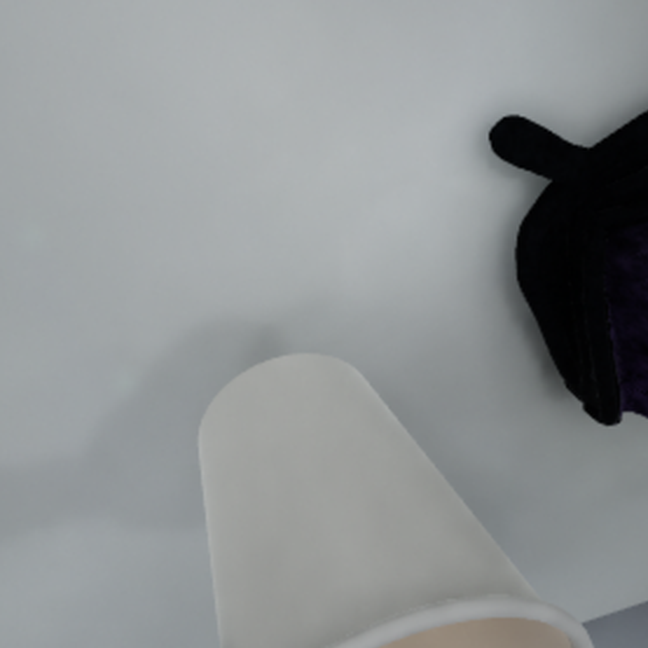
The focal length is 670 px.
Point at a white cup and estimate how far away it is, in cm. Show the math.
Position in the image: (309, 541)
Edges: (215, 599), (523, 577)
Size in pixels = sqrt((523 - 215)^2 + (599 - 577)^2) = 309 px
Physical size: about 5.8 cm
Depth = focal length * physical size / size in pixels = 670 * 5.8 / 309 = 12.6 cm
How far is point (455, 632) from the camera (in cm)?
15.6
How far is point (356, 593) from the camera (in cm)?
11.3
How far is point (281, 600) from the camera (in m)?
0.119
